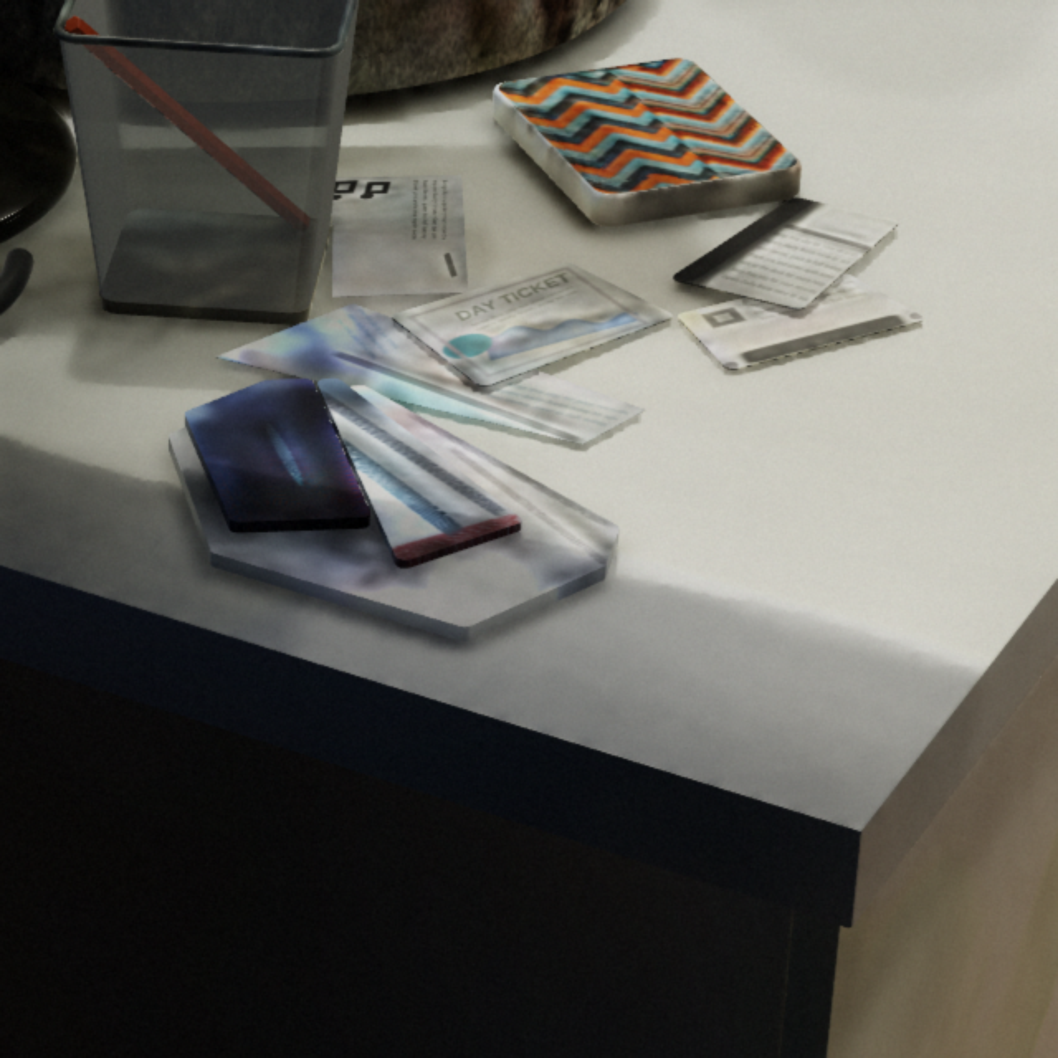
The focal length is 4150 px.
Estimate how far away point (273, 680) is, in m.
1.23
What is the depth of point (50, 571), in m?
1.26
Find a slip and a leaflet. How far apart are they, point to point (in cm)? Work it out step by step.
Slip: at (387, 228), depth ≈ 146.2 cm
Leaflet: at (346, 331), depth ≈ 139.5 cm
Gap in the image plane ≈ 4.1 cm
Depth gap = 146.2 - 139.5 = 6.7 cm
Distance = √(gap in the image plane² + depth gap²) = √(4.1² + 6.7²) = 7.9 cm
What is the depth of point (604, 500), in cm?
131.0
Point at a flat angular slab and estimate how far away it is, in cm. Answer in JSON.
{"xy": [518, 567], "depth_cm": 126.1}
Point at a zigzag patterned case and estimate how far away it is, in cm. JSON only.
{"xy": [645, 166], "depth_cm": 148.8}
